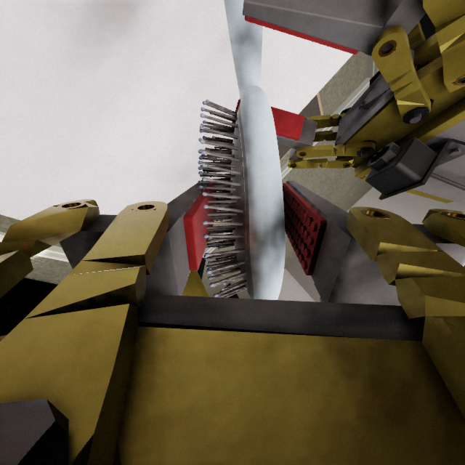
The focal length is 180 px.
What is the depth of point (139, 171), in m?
0.270
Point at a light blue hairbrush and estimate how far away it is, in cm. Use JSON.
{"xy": [251, 139], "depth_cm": 7.2}
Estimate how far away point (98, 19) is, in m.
0.171
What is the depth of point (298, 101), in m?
0.323
